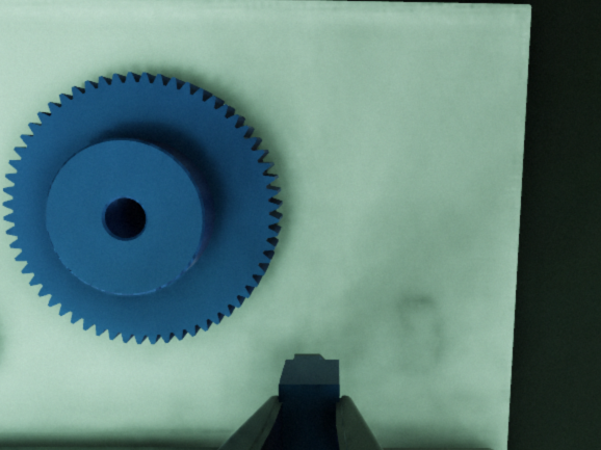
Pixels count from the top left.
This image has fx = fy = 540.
The depth at the small blue block at (310, 437) is 11 cm.
The Euclidean distance from the small blue block at (310, 437) to the large blue gear at (191, 209) measures 5 cm.
From the camera, the point at (215, 347) is more distant than the point at (194, 173) by 2 cm.
